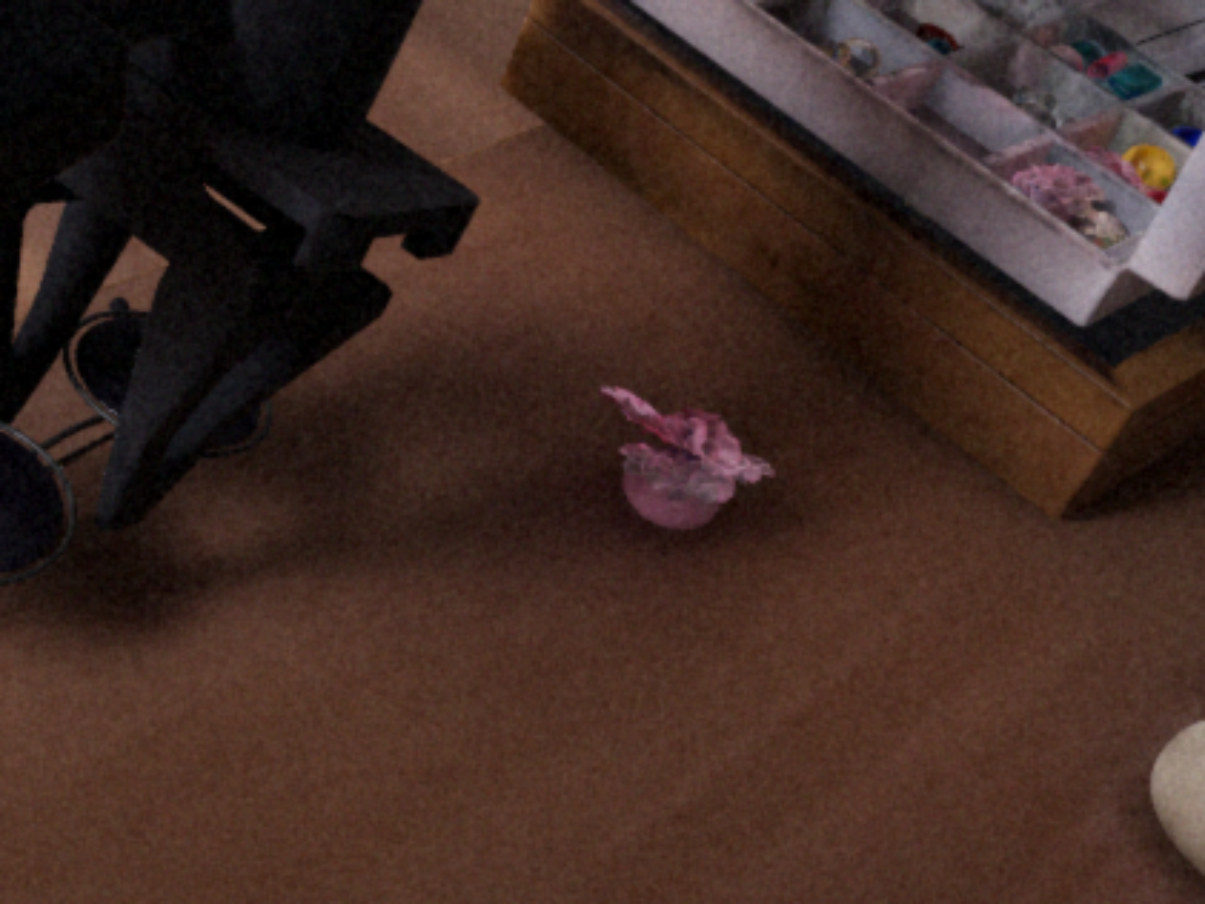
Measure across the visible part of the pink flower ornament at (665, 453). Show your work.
True span ≈ 3.2 cm
Edge pixels: (627, 495), (705, 412)
Span in pixels = √((705 - 627)² + (495 - 412)²) = 114 px
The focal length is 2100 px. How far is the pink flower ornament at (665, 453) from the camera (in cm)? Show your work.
Depth = focal length · true span / span in pixels = 2100 · 3.2 / 114 = 58.9 cm
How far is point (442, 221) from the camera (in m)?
0.436
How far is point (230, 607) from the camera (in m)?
0.496
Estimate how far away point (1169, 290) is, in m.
0.601
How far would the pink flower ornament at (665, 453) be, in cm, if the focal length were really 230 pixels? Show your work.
Depth = focal length · true span / span in pixels = 230 · 3.2 / 114 = 6.5 cm
